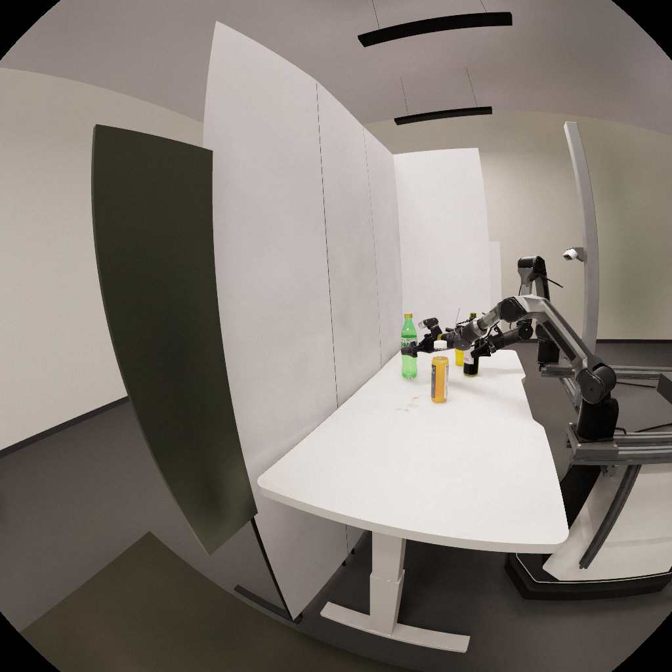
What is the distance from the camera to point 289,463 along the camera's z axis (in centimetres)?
61.9

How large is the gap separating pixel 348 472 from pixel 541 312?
22.19 inches

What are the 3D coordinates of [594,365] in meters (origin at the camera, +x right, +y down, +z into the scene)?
(0.549, 0.062, 0.466)

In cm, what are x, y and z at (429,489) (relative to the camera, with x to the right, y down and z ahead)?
(17.5, 28.8, 49.1)

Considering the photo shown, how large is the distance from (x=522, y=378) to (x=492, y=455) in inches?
21.27

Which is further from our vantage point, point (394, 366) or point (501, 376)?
point (394, 366)

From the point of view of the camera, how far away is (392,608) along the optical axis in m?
0.588

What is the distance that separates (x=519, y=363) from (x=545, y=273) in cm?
41.2

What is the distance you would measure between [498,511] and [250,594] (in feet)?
3.369

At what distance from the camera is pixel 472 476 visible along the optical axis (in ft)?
1.664

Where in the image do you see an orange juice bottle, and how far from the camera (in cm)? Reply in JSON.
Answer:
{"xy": [441, 391], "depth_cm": 84.3}

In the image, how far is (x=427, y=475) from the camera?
535mm

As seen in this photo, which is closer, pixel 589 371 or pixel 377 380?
pixel 589 371

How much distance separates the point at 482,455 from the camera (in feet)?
1.867

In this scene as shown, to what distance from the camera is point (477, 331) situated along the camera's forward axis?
2.635 ft

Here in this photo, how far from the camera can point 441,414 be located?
0.788 meters

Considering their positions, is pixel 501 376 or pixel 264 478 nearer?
pixel 264 478

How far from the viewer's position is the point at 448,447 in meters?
0.621
